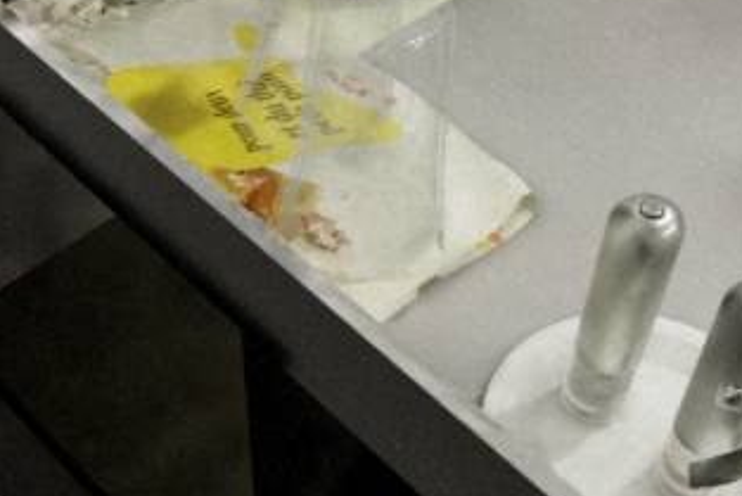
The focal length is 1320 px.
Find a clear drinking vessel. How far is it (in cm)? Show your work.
Location: (387, 36)
Opposite edges: (301, 117), (447, 129)
Span in the image = √((447 − 301)² + (129 − 117)²) = 146 px
Actual span ≈ 11.5 cm
Depth = focal length × actual span ÷ span in the image = 1320 × 11.5 ÷ 146 = 104.0 cm
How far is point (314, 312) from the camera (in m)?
0.997
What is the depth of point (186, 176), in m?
1.055
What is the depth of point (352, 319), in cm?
96.5
